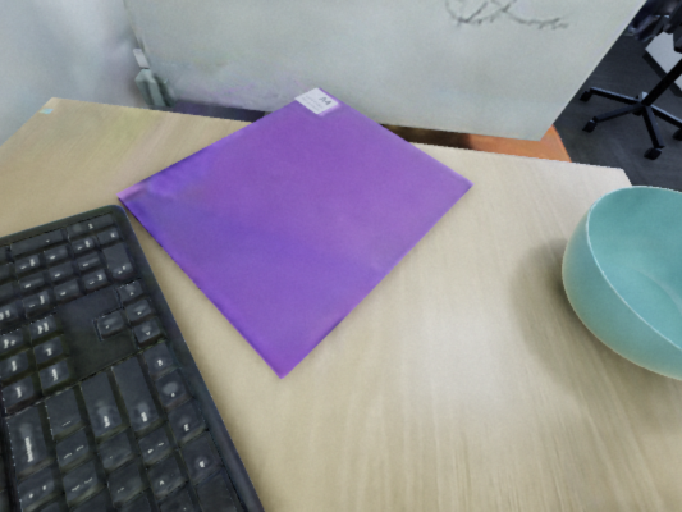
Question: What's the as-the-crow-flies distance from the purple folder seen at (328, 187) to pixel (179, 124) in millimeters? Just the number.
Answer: 210

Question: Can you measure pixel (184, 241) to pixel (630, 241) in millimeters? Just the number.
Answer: 433

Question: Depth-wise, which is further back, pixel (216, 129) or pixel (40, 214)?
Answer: pixel (216, 129)

